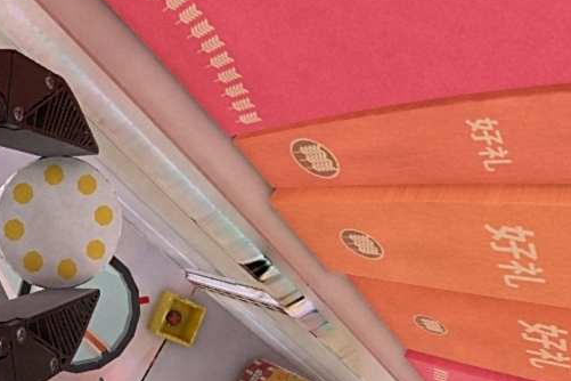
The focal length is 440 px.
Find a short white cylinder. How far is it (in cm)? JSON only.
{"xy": [57, 199], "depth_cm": 18.0}
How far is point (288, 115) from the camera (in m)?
0.34
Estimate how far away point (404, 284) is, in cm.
46.7
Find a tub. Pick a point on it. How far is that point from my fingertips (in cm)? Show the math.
Where the fingertips would meet: at (77, 222), depth ≈ 19.4 cm
Tub: at (166, 300), depth ≈ 58.4 cm
Ahead = object depth − fingertip depth = 58.4 − 19.4 = 39.0 cm
Right of the fingertips ≈ -2.7 cm
Down from the fingertips ≈ 9.2 cm
Distance = √(ahead² + right² + down²) = √(39.0² + (-2.7)² + 9.2²) = 40.2 cm
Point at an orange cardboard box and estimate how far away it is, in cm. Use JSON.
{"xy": [456, 232], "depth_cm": 31.1}
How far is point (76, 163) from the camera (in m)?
0.18
